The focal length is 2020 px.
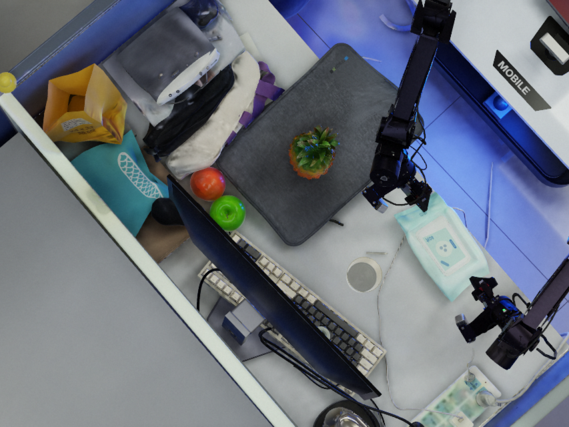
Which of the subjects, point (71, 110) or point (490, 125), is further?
point (490, 125)

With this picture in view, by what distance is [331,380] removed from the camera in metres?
4.374

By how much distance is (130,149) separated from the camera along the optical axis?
4.577m

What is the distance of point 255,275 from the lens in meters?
4.105

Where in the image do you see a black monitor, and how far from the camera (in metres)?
(293,328), 4.142 metres

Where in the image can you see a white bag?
(248,93)

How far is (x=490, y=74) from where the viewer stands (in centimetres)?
466.6

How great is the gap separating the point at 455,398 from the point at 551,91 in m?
0.744

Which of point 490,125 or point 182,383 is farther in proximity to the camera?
point 490,125

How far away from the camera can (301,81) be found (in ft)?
15.180

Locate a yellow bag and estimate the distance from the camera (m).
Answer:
[80,121], 4.401 m

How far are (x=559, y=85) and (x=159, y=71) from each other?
926mm

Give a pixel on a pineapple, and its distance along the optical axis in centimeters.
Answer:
(317, 150), 448.4 centimeters

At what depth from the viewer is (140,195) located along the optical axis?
178.77 inches

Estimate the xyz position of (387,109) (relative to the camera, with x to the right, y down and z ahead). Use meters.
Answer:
(0.237, -0.239, 4.631)

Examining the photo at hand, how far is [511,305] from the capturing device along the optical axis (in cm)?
443.5

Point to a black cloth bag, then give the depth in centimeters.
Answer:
(162, 139), 455.4 centimeters

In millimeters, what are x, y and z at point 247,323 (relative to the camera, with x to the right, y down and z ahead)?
(-77, 231, 4221)

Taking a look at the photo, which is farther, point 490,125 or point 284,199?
point 490,125

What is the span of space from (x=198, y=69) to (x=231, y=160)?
0.217 metres

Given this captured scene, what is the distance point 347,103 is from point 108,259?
65.2cm

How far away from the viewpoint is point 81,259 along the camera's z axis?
15.075 ft
